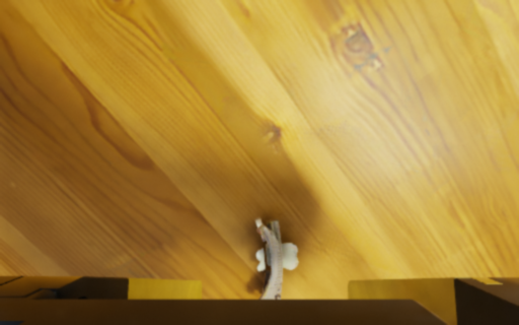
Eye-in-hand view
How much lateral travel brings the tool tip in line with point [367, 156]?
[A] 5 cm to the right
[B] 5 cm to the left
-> A
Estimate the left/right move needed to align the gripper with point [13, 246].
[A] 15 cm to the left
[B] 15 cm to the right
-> A
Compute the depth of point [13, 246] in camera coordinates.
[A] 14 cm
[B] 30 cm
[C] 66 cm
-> A
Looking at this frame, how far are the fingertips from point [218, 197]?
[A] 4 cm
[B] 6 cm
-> B
